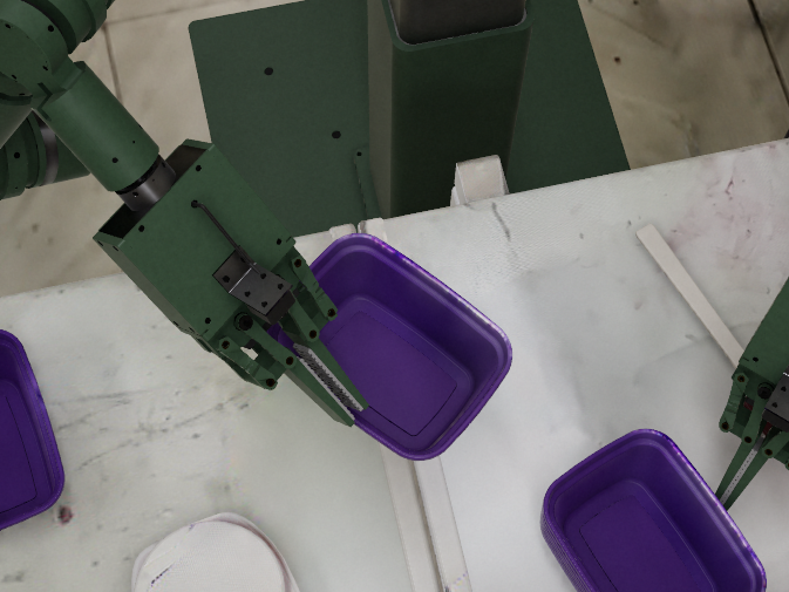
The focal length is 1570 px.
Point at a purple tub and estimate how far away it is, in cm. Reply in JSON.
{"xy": [645, 556], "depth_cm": 127.9}
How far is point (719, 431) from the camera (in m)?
1.374
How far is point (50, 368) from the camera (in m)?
1.370
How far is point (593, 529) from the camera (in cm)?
128.5
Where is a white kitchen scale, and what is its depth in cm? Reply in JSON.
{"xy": [210, 587], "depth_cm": 126.9}
